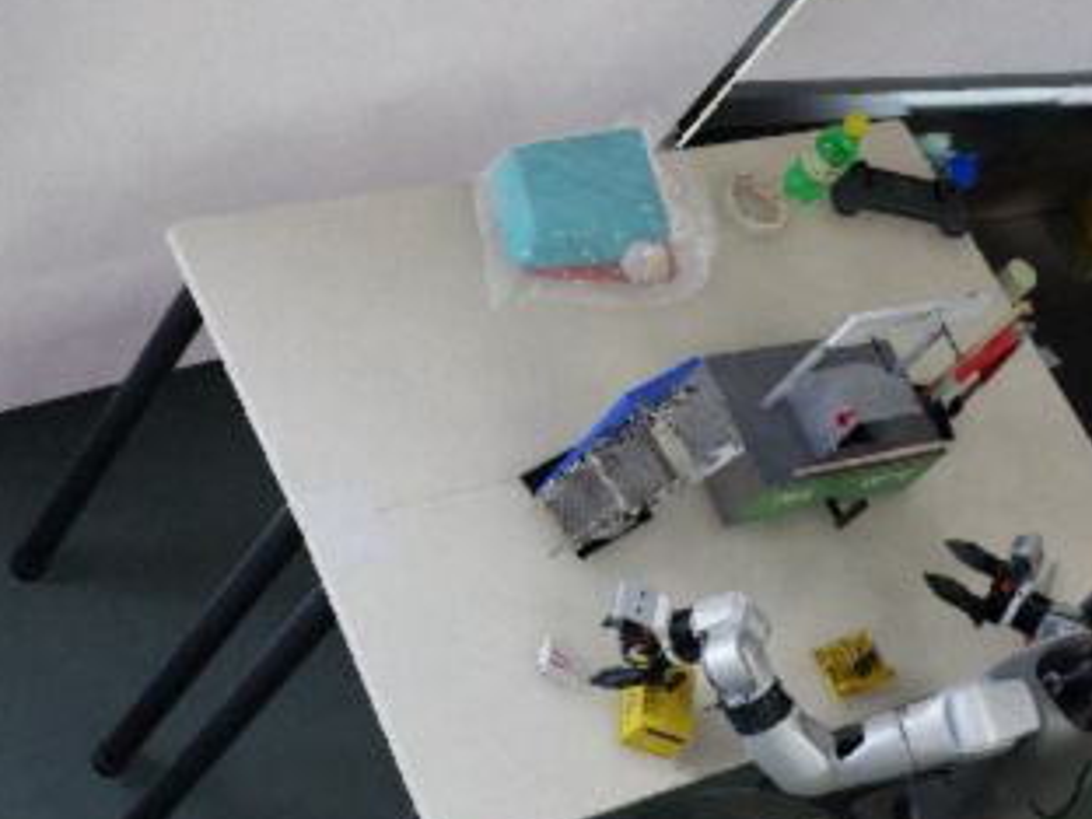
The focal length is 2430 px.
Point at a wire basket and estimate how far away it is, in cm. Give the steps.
Location: (600, 495)
Endpoints: (549, 528), (721, 409)
Size in pixels = √((721 − 549)² + (528 − 409)²) = 209 px
Actual size ≈ 24.1 cm
Distance from the camera = focal length × actual size / size in pixels = 2430 × 24.1 / 209 = 280.2 cm
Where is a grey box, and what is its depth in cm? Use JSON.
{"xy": [834, 397], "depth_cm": 286.9}
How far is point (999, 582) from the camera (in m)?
2.878
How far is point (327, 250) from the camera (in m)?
2.847
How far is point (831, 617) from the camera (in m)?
2.922
